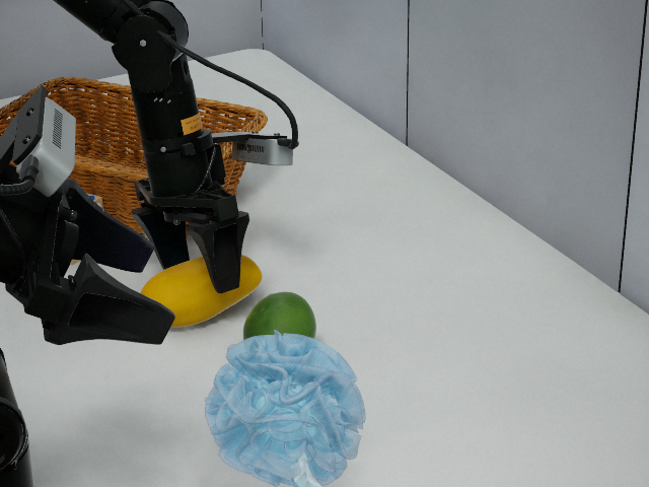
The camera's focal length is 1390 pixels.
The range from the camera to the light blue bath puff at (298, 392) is 1.08 m.
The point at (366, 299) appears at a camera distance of 1.36 m.
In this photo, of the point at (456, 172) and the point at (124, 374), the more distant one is the point at (456, 172).
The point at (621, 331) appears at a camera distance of 1.30 m.
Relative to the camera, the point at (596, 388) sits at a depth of 1.22 m.
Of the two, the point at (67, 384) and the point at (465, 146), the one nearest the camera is the point at (67, 384).
